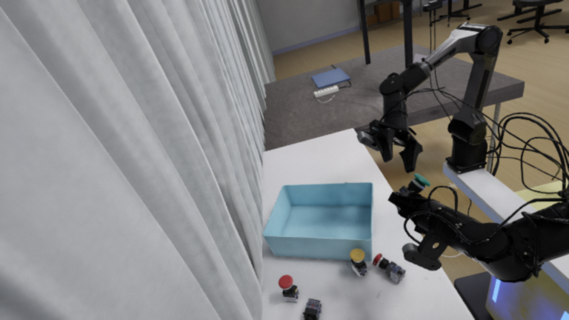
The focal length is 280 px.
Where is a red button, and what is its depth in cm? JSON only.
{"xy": [391, 272], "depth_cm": 71.0}
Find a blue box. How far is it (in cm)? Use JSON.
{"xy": [321, 220], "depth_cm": 95.9}
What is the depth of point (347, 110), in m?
1.64
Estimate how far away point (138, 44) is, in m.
0.35
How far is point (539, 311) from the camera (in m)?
0.84
